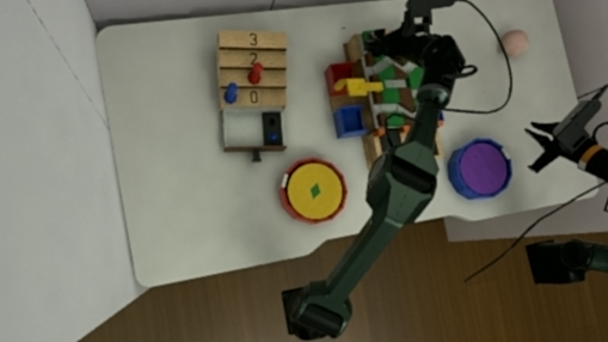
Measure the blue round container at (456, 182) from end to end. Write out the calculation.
Physical size ≈ 16.1 cm
Edges: (446, 169), (512, 169)
Apparent size = 512 − 446 = 66 px
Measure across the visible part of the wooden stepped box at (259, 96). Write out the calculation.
Physical size ≈ 15.2 cm
Edges: (218, 96), (286, 96)
Apparent size = 286 − 218 = 68 px
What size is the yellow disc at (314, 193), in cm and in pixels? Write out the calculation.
Physical size ≈ 12.4 cm
Edges: (314, 163), (314, 218)
Apparent size = 218 − 163 = 55 px
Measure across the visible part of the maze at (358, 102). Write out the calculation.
Physical size ≈ 12.4 cm
Edges: (330, 108), (383, 97)
Apparent size = √((383 − 330)² + (108 − 97)²) = 54 px
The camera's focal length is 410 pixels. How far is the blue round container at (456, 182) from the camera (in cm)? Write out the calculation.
Depth = focal length × physical size ÷ apparent size = 410 × 16.1 ÷ 66 = 100.0 cm
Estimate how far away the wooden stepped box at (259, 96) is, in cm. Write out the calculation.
Depth = focal length × physical size ÷ apparent size = 410 × 15.2 ÷ 68 = 91.6 cm
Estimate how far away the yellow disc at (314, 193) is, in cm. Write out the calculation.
Depth = focal length × physical size ÷ apparent size = 410 × 12.4 ÷ 55 = 92.4 cm
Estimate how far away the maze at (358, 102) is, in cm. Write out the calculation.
Depth = focal length × physical size ÷ apparent size = 410 × 12.4 ÷ 54 = 94.1 cm
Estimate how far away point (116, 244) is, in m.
0.753
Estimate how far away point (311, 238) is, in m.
0.959
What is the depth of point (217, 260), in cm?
91.9
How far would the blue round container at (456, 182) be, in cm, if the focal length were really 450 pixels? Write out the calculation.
Depth = focal length × physical size ÷ apparent size = 450 × 16.1 ÷ 66 = 109.8 cm
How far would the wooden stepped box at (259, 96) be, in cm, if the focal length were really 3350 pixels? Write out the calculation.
Depth = focal length × physical size ÷ apparent size = 3350 × 15.2 ÷ 68 = 748.8 cm
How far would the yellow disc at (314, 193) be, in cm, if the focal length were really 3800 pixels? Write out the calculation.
Depth = focal length × physical size ÷ apparent size = 3800 × 12.4 ÷ 55 = 856.7 cm
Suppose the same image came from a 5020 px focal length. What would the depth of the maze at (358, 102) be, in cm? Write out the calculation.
Depth = focal length × physical size ÷ apparent size = 5020 × 12.4 ÷ 54 = 1152.7 cm
